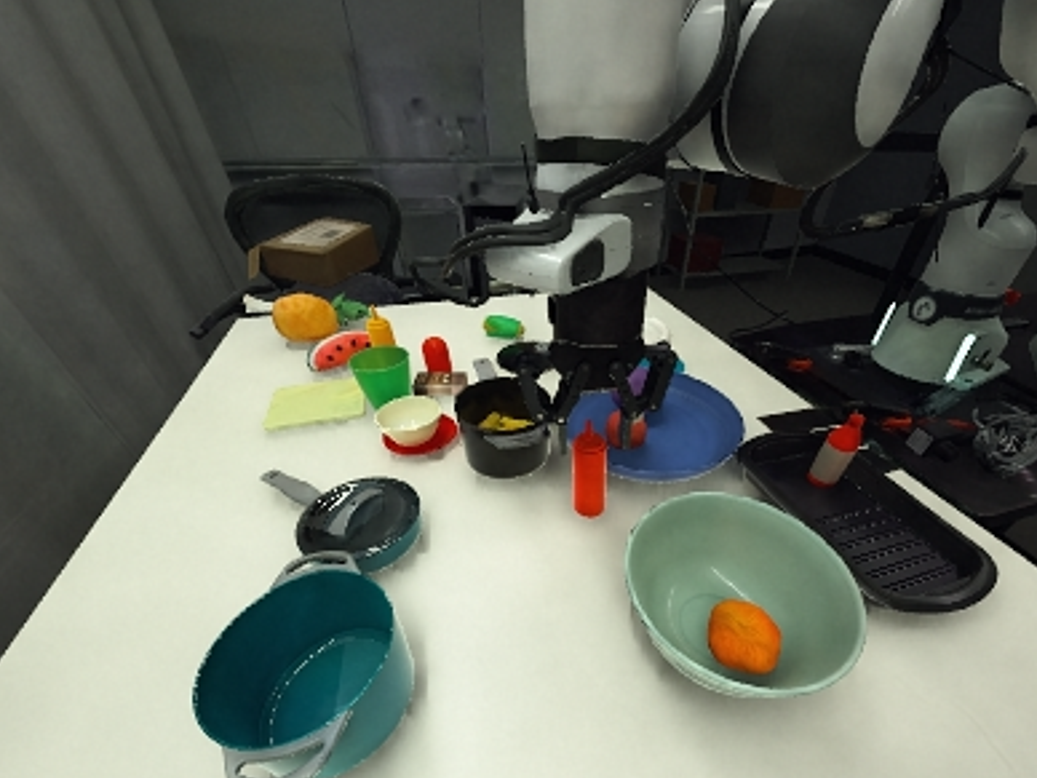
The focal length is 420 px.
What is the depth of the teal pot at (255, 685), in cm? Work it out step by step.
Real size ≈ 13.0 cm
Opposite edges: (264, 594), (343, 772)
Size in the image = √((343 − 264)² + (772 − 594)²) = 195 px
Distance from the camera = focal length × real size ÷ size in the image = 420 × 13.0 ÷ 195 = 28.0 cm
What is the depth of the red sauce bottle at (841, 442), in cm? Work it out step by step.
Real size ≈ 9.6 cm
Opposite edges: (816, 486), (859, 414)
Size in the image = √((859 − 816)² + (486 − 414)²) = 84 px
Distance from the camera = focal length × real size ÷ size in the image = 420 × 9.6 ÷ 84 = 48.0 cm
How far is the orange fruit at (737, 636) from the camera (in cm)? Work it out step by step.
Real size ≈ 5.1 cm
Opposite edges: (708, 636), (780, 636)
Size in the image = 780 − 708 = 72 px
Distance from the camera = focal length × real size ÷ size in the image = 420 × 5.1 ÷ 72 = 29.8 cm
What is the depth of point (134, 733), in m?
0.300
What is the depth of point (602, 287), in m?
0.294
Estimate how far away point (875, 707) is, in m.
0.324
